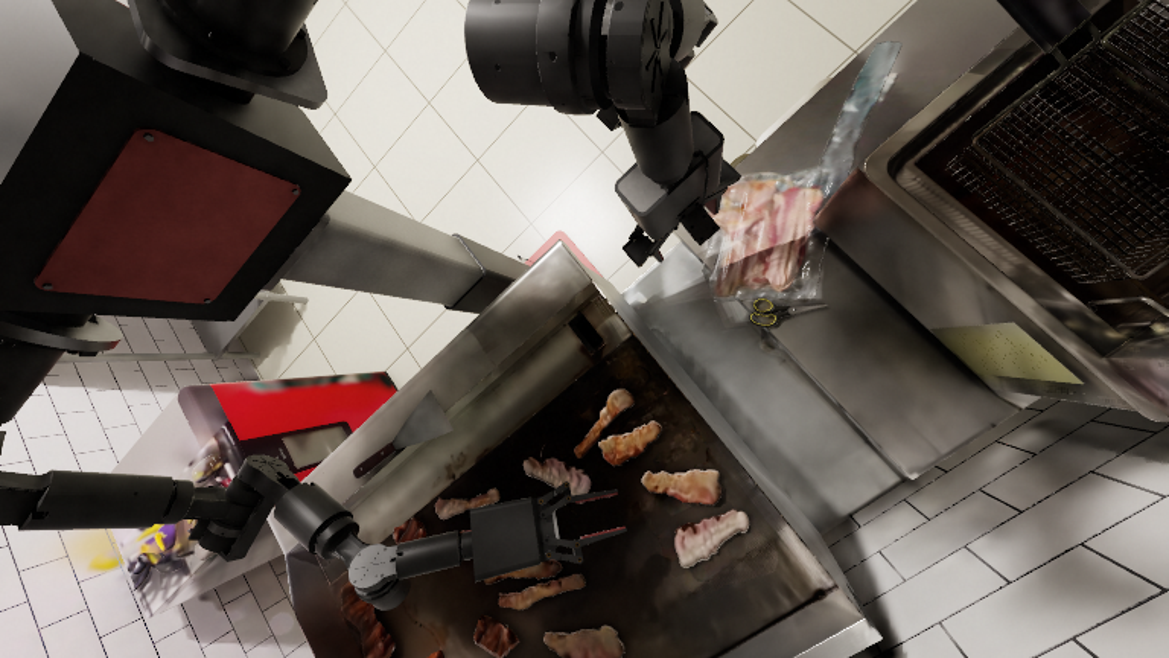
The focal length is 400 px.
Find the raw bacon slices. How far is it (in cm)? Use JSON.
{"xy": [746, 253], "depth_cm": 83.6}
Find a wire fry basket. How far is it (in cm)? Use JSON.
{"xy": [1051, 20], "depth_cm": 36.2}
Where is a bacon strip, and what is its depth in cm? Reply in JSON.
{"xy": [452, 504], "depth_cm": 78.6}
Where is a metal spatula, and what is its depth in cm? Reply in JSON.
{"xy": [420, 430], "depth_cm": 76.5}
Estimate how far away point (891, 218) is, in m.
0.573
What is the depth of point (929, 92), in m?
0.768
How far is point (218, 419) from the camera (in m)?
1.283
